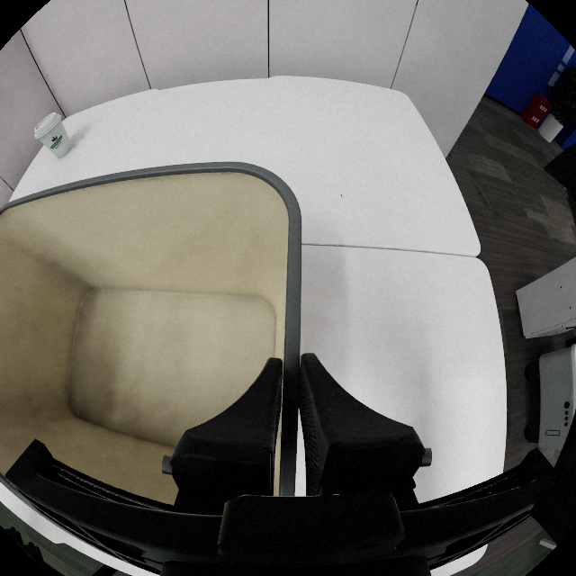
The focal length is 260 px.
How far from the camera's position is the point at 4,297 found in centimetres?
17.2

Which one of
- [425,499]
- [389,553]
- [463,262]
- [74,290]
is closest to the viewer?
[389,553]

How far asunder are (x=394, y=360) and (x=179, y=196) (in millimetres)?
313

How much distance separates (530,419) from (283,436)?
171.9cm

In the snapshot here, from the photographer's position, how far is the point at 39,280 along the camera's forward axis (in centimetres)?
23.2

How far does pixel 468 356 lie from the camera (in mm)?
317

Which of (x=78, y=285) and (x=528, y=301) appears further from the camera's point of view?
(x=528, y=301)

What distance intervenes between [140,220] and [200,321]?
164mm

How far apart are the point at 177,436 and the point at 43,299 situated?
0.863 ft

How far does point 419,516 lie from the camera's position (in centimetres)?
2.6

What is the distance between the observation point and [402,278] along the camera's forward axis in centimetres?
35.8

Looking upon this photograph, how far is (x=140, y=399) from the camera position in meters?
0.280

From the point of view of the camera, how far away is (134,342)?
12.08 inches

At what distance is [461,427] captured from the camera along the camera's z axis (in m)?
0.279

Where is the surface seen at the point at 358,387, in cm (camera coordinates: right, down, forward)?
(9.0, 12.7, 30.3)

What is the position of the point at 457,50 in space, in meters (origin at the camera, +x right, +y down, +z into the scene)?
(0.562, -0.786, 0.451)

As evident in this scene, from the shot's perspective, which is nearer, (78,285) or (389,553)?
(389,553)
